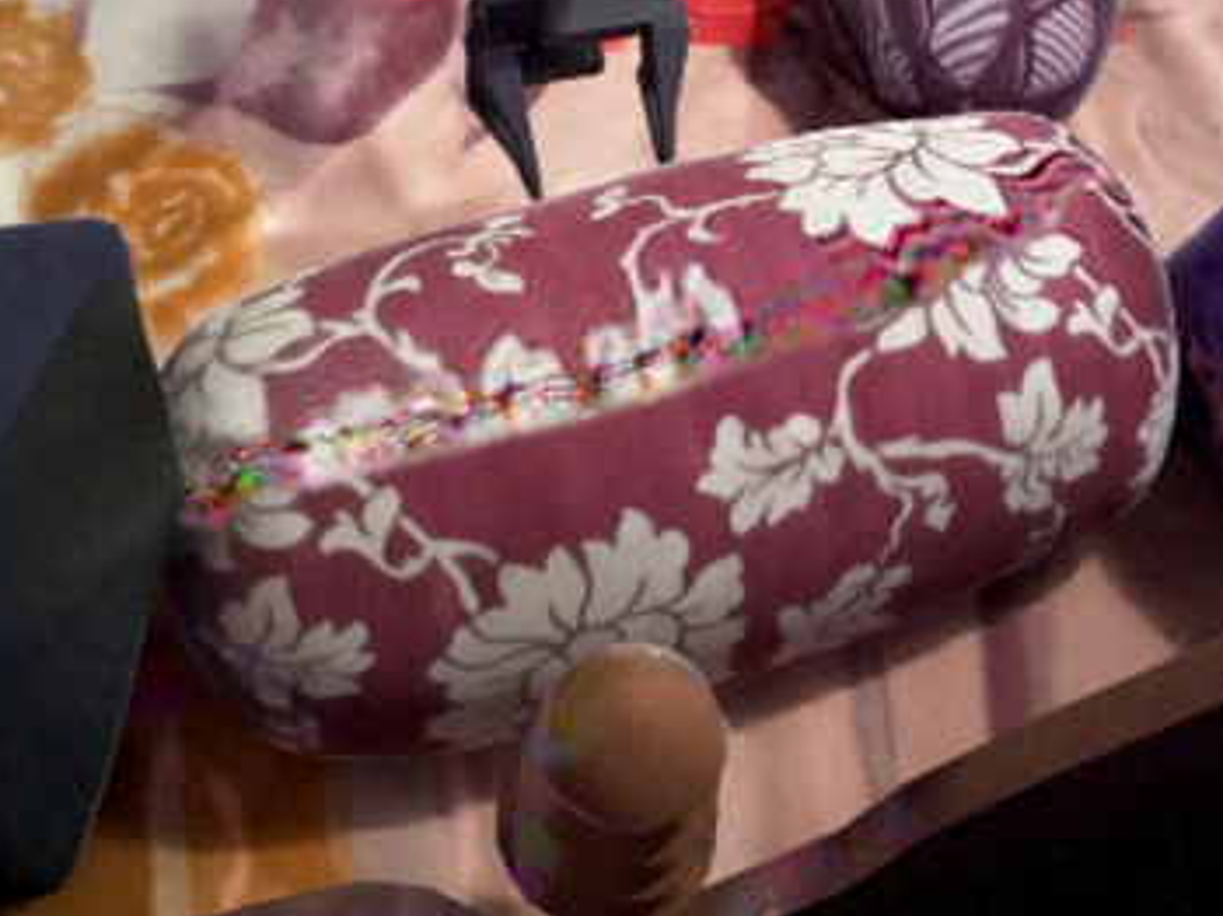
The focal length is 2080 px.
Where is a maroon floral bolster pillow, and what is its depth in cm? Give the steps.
Location: (753, 428)
Edges: (594, 185), (735, 678)
Size in the image = sqrt((735 - 594)**2 + (678 - 185)**2) = 513 px
Physical size ~ 22.7 cm
Distance from the camera = focal length * physical size / size in the image = 2080 * 22.7 / 513 = 92.0 cm
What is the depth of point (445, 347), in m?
0.867
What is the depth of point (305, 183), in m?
1.190
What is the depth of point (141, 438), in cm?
82.3
